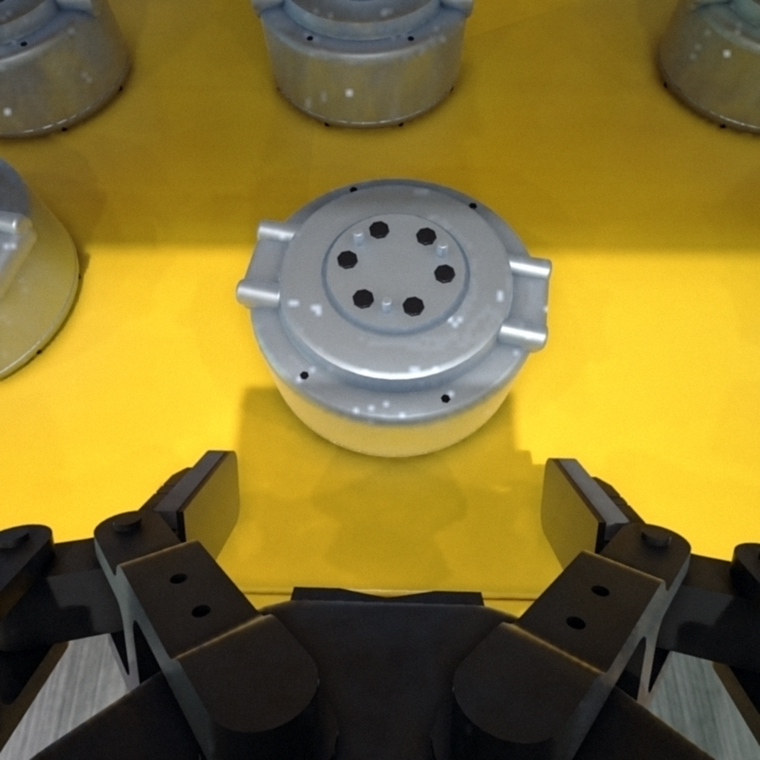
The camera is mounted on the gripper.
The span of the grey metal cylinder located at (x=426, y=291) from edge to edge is 89 mm.
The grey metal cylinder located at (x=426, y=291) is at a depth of 155 mm.
